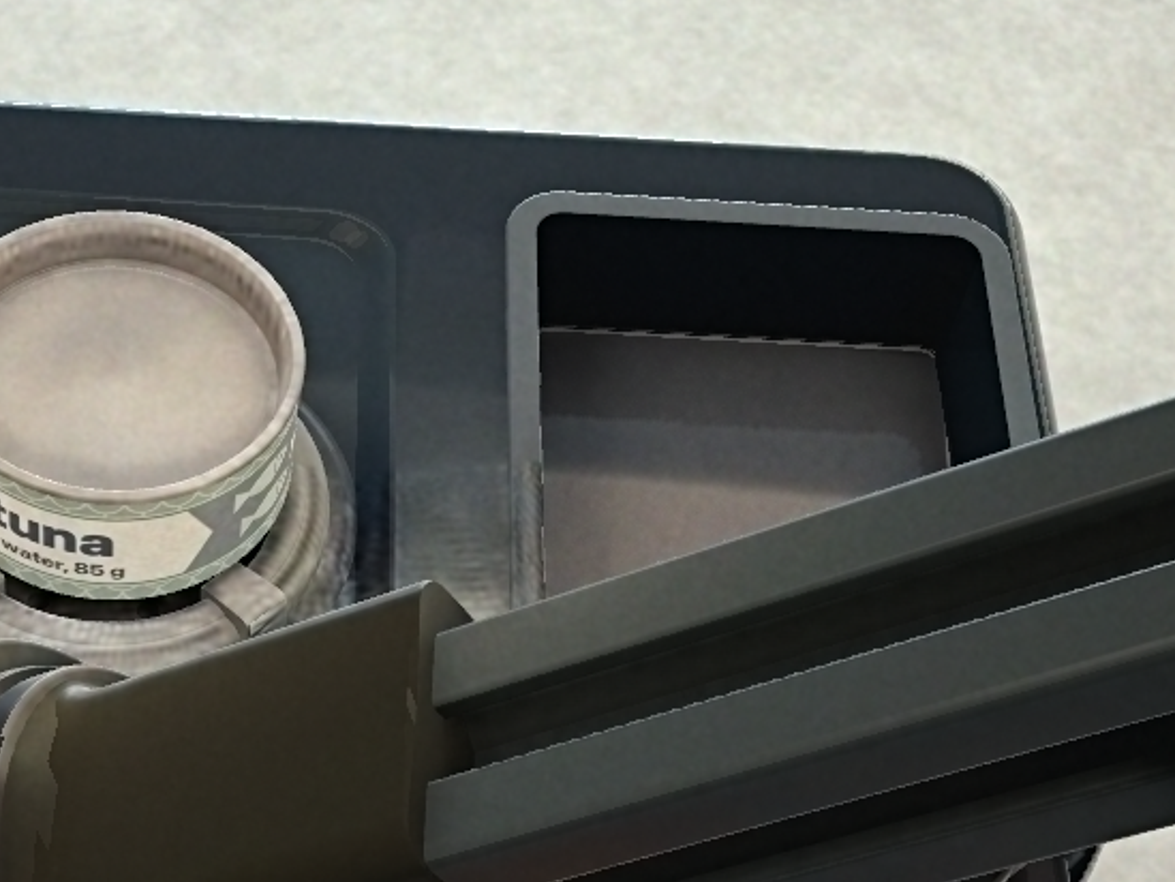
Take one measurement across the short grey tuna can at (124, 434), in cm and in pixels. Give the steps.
True size: about 7.2 cm
Endpoints: (70, 214), (164, 594)
Size in pixels = sqrt((164 - 70)^2 + (594 - 214)^2) = 391 px
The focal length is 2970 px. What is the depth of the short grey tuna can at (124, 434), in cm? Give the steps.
Distance from the camera = focal length * true size / size in pixels = 2970 * 7.2 / 391 = 54.7 cm
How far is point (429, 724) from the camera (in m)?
0.213
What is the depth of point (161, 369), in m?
0.529
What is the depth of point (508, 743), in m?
0.216
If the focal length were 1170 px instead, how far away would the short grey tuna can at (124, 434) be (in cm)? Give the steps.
Distance from the camera = focal length * true size / size in pixels = 1170 * 7.2 / 391 = 21.5 cm
